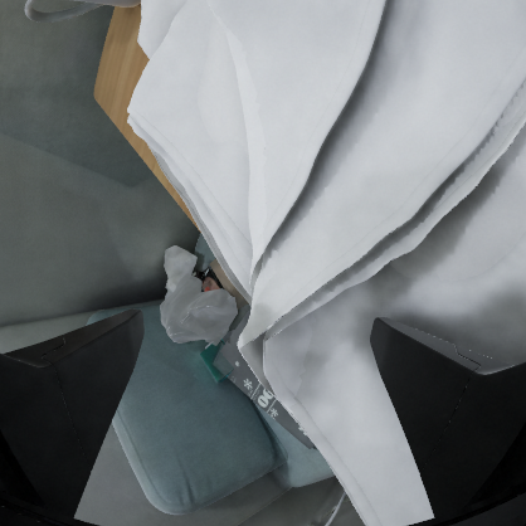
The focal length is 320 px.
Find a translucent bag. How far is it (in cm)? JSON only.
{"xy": [207, 317], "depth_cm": 58.7}
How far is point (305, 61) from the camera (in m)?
0.10
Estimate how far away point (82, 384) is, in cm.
6.7
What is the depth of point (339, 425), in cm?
12.5
